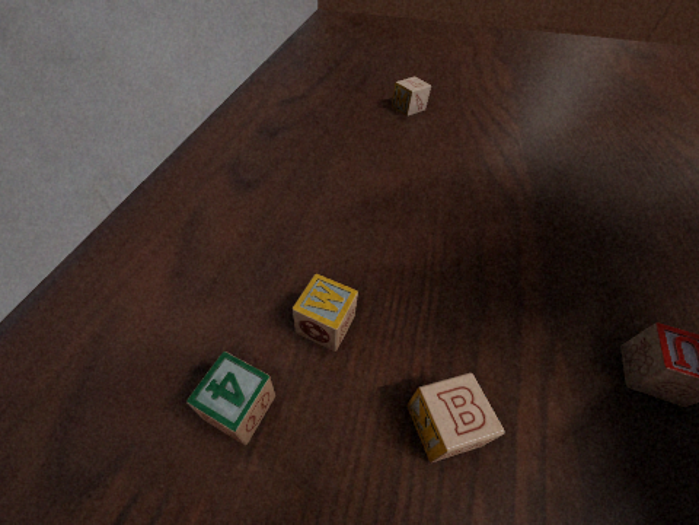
Measure how much further back the spot at 166,105 is relative to the block @ 447,432. I need it in centimetres. Format: JSON
=> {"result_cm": 15.1}
please estimate depth for the spot at 555,410
I need it in centimetres. Format: JSON
=> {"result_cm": 19.7}
Which of the spot at 309,21 and the spot at 127,509 is the camera farther from? Format: JSON
=> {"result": "spot at 309,21"}
Find the distance between the spot at 86,183 and the camera. I need it in centimetres. Format: JSON
=> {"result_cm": 24.0}
Is the spot at 594,162 nearer than 80 centimeters to the camera or not? Format: JSON
=> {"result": true}
What is the distance between the spot at 127,509 and the spot at 86,183, measured point to point? I need it in centimetres. Format: JSON
=> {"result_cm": 22.3}
In three-dimensional space, how far apart are the spot at 555,410 and the block @ 447,432? I need it in centimetres. Format: JSON
=> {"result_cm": 8.1}
